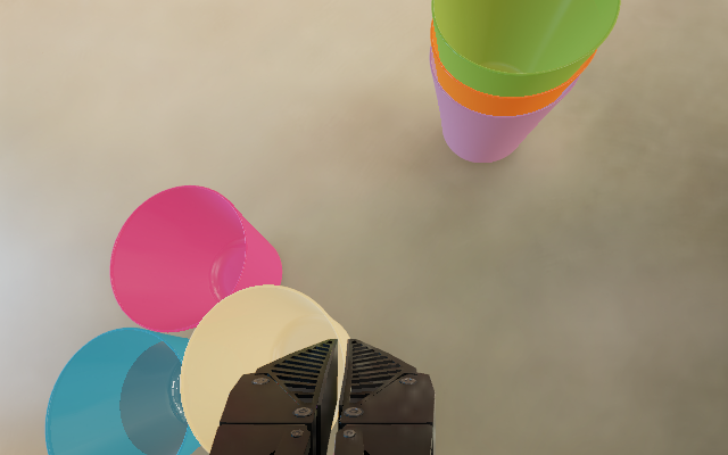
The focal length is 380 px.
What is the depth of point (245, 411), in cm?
10.3
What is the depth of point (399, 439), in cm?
8.8
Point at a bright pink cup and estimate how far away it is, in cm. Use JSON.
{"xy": [198, 239], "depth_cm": 25.6}
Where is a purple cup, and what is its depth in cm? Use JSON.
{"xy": [457, 127], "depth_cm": 22.3}
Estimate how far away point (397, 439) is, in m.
0.09
